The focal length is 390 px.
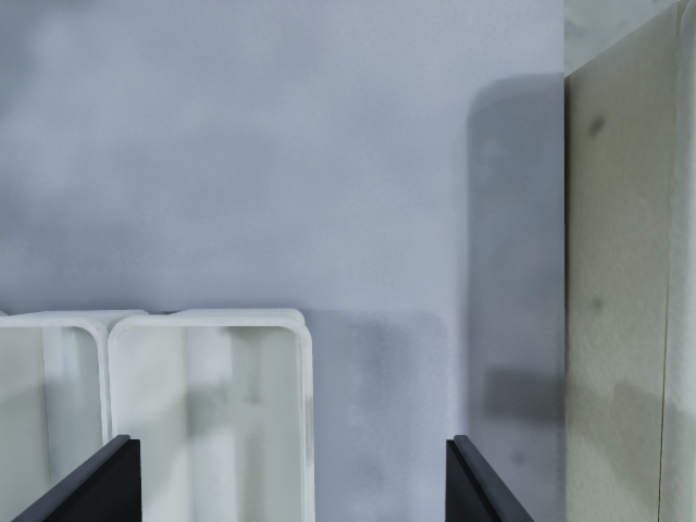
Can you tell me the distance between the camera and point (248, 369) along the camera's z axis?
237 mm

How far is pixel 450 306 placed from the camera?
238 millimetres

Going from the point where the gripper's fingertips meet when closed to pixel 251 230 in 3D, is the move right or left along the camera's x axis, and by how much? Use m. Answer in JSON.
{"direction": "left", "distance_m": 0.042}

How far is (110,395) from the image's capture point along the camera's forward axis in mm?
174

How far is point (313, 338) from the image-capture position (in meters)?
0.239

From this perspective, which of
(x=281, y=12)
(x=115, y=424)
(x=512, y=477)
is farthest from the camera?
(x=512, y=477)

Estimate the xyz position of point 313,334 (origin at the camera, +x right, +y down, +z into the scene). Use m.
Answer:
(-0.021, 0.045, 0.238)

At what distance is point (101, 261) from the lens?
234 millimetres

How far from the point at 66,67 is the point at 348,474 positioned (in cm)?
29.9

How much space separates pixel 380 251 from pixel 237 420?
0.444ft

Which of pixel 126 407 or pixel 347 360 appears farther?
pixel 347 360

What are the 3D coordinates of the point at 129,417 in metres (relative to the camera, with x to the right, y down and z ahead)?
(-0.102, 0.073, 0.180)

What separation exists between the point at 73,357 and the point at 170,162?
13.3 cm

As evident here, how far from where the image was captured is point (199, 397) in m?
0.237

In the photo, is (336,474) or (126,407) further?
(336,474)

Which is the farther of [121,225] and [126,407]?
[121,225]

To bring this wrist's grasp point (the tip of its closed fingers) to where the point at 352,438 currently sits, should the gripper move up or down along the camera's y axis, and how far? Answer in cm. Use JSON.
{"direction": "down", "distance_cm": 4.5}

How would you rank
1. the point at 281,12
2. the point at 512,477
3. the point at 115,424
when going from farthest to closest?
the point at 512,477 > the point at 281,12 > the point at 115,424

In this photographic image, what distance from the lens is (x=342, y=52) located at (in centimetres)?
22.8

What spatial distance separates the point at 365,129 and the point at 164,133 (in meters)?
0.120

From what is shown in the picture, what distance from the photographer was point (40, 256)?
0.233 m

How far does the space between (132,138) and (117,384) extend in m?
0.143

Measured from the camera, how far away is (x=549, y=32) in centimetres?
22.9

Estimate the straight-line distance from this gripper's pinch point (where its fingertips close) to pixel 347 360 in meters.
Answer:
0.127

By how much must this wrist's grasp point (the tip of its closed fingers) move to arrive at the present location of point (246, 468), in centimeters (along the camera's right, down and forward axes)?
(-4.7, 6.3, 12.7)

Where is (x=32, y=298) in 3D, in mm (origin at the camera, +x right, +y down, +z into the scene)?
(-195, 23, 234)

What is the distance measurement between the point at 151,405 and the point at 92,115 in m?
0.171
